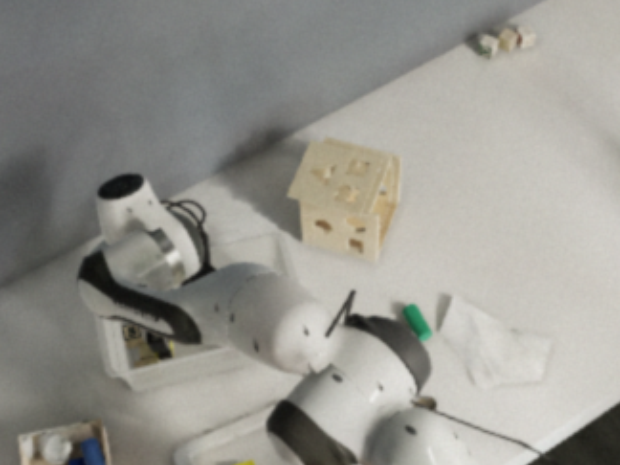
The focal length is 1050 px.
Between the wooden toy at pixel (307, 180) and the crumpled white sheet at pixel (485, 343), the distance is 0.41 meters.
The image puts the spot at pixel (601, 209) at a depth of 1.93 meters.
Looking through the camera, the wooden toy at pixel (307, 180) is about 1.81 meters away.
